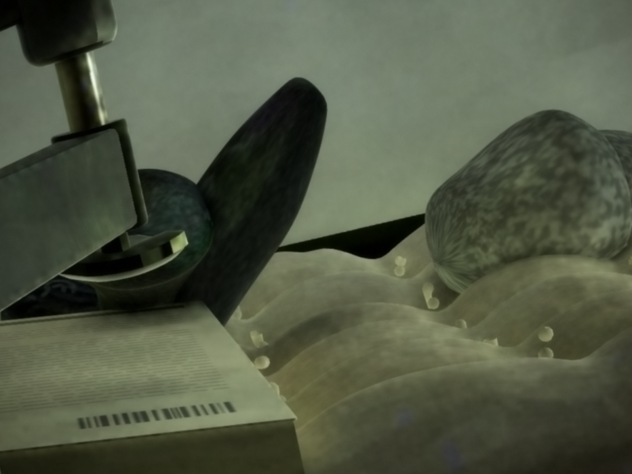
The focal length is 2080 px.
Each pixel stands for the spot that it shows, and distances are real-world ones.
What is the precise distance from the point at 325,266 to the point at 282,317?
0.235ft

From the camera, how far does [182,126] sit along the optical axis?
0.932m

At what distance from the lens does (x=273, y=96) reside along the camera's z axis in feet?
2.344

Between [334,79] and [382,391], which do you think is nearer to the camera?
[382,391]

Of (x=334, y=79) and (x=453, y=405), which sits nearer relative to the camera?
(x=453, y=405)

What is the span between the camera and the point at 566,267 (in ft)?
2.453

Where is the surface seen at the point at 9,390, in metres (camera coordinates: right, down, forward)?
(-0.089, 0.045, 0.606)

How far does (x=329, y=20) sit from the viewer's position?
93.3cm

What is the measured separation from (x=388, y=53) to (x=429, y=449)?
426mm

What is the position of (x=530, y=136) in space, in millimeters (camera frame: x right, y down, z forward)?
(80, -37, 774)

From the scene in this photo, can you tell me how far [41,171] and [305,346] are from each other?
0.271m

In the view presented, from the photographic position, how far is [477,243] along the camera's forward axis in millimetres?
769

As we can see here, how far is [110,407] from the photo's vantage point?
0.568 meters

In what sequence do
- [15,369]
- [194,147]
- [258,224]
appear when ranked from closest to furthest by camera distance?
[15,369] < [258,224] < [194,147]

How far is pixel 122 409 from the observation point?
1.849 ft

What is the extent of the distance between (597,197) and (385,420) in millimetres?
237

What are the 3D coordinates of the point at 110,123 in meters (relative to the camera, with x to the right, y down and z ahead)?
(-0.056, -0.031, 0.572)

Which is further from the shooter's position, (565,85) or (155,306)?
(565,85)

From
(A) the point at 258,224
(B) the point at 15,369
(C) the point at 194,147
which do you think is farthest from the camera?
(C) the point at 194,147

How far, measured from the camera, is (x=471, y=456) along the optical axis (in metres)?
0.532

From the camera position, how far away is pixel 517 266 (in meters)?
0.754

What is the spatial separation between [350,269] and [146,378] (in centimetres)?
26.8

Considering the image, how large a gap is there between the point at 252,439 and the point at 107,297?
214mm
